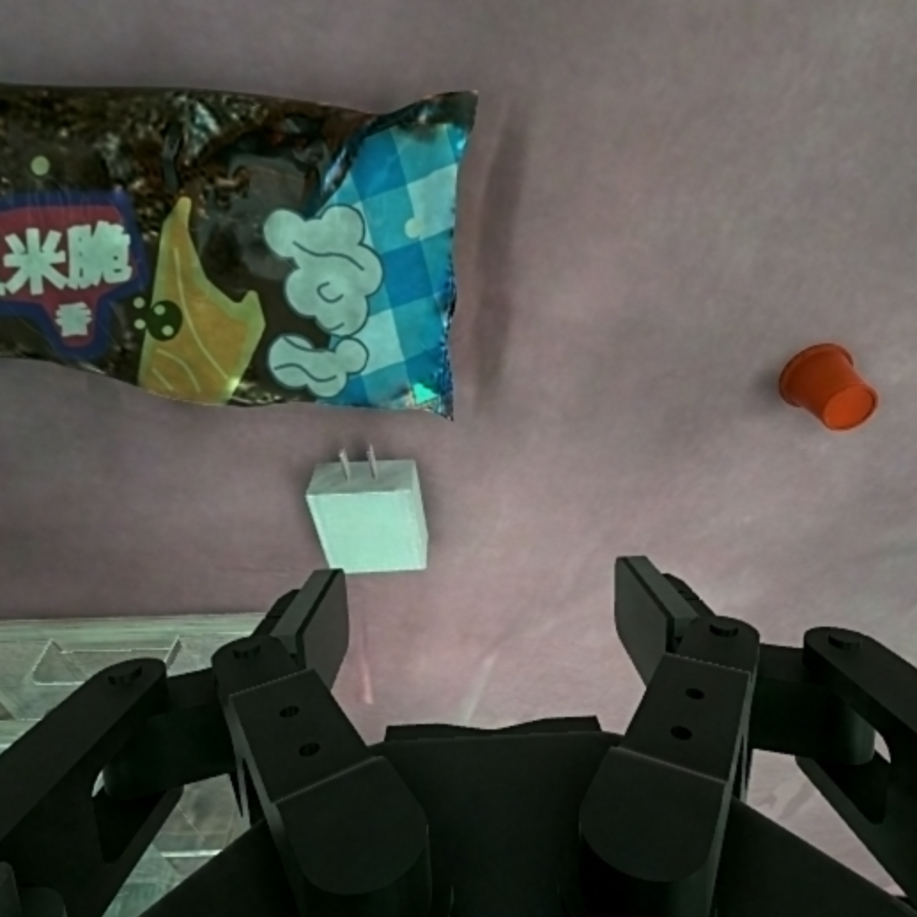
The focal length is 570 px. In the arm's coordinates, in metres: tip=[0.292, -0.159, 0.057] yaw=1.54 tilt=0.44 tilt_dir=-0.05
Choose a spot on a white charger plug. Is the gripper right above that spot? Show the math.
White charger plug: at (369, 505)
Going straight down, the gripper lands at: (471, 378)
Gap right in the picture ≈ -0.047 m
Gap up in the picture ≈ -0.049 m
Picture right, in the arm's axes = (cos(yaw), sin(yaw)) = (cos(1.54), sin(1.54)) = (0.031, 1.000)
Picture up, in the arm's axes = (-sin(yaw), cos(yaw)) = (-1.000, 0.031)
Move = gap right * picture right + gap up * picture up = -0.047 * (0.031, 1.000) + (-0.049) * (-1.000, 0.031) = (0.048, -0.049) m
New position = tip + move = (0.292, -0.159) + (0.048, -0.049) = (0.340, -0.208) m
Distance to move = sqrt(0.048^2 + (-0.049)^2) = 0.069 m
Lined up (within 0.02 m)? 0.069 >= 0.02, so no
